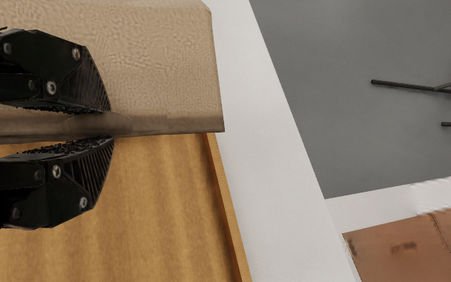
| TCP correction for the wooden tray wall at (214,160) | 49 millimeters right; 32 millimeters down. |
